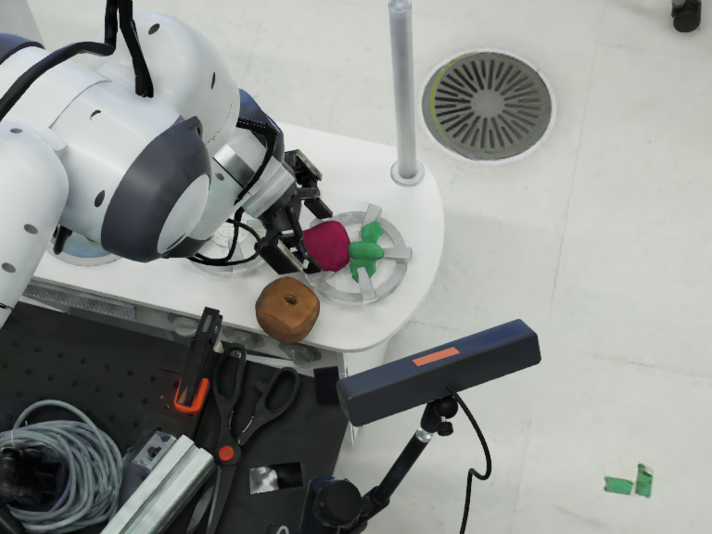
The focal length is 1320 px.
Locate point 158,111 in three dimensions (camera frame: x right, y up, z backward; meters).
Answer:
(-0.147, 0.115, -0.979)

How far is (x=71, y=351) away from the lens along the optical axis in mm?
1357

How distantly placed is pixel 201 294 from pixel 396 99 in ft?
1.158

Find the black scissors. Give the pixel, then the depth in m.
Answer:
[222, 476], 1.297 m

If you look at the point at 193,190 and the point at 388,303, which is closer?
the point at 193,190

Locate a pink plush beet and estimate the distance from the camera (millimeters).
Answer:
(336, 246), 1641 millimeters

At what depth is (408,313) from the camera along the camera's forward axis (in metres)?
1.655

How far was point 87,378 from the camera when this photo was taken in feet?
4.409

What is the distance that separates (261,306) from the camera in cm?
160.7

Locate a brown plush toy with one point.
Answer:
[292, 312]

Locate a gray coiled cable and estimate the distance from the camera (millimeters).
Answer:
(66,518), 1253 millimeters

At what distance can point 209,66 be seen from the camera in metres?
1.047

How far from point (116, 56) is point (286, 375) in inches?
17.67

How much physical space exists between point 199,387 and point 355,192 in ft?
1.592

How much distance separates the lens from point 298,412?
1.333 m

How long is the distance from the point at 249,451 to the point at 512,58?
1250 millimetres

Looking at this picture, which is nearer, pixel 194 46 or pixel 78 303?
pixel 194 46

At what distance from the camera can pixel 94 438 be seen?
130.6cm

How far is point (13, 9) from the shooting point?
165.9 centimetres

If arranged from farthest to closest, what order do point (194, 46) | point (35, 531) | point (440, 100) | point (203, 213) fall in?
point (440, 100), point (203, 213), point (35, 531), point (194, 46)

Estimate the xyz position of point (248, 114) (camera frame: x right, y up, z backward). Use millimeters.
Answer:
(-109, 155, -1339)
